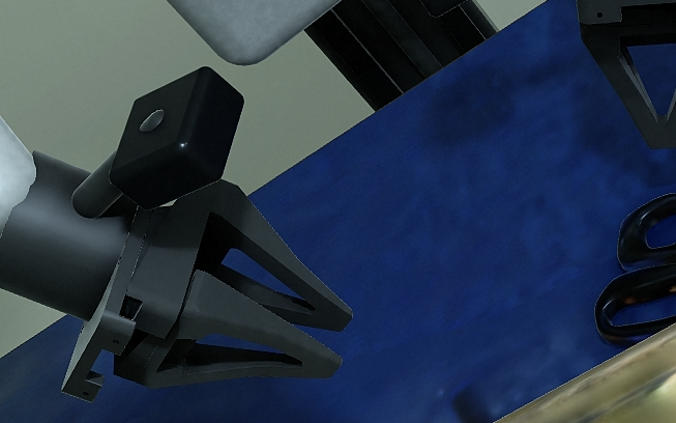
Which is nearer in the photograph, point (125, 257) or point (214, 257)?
point (125, 257)

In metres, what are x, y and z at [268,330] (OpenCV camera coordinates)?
(-0.028, 0.047, 0.725)

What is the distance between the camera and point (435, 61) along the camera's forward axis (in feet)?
4.150

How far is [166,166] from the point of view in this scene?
65.4 centimetres

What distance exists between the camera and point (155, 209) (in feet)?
2.364

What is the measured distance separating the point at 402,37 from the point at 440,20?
0.095 ft

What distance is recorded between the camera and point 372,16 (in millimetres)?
1242

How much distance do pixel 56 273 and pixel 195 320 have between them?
0.058 meters

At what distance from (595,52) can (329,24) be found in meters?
0.403

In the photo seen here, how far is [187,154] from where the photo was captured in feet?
2.124

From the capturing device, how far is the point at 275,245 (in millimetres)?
745

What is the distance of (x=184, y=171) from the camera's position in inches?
25.75

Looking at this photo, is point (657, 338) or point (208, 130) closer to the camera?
point (208, 130)

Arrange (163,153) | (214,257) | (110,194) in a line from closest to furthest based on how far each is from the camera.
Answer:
(163,153) → (110,194) → (214,257)

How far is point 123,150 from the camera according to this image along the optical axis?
671 millimetres

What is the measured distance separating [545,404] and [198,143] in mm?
197

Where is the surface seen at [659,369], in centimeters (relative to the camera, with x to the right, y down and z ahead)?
(13.2, 6.5, 74.7)
